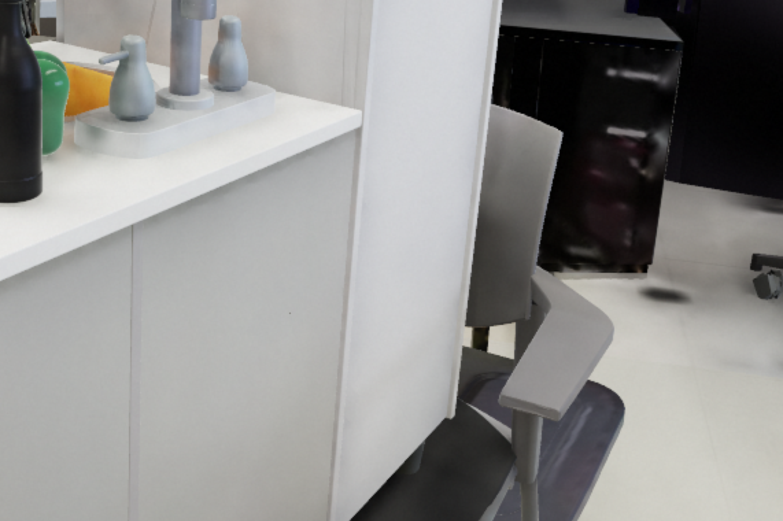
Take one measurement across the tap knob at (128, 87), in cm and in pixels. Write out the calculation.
Real span: about 4.7 cm
Opposite edges: (120, 45), (136, 121)
Apparent span = sqrt((136 - 120)^2 + (121 - 45)^2) = 78 px
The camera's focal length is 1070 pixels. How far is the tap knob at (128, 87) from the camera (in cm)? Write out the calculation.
Depth = focal length * real span / apparent span = 1070 * 4.7 / 78 = 64.5 cm
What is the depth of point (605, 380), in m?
2.19
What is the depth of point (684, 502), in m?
1.81
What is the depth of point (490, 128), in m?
1.15
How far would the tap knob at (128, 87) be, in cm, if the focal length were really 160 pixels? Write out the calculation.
Depth = focal length * real span / apparent span = 160 * 4.7 / 78 = 9.6 cm
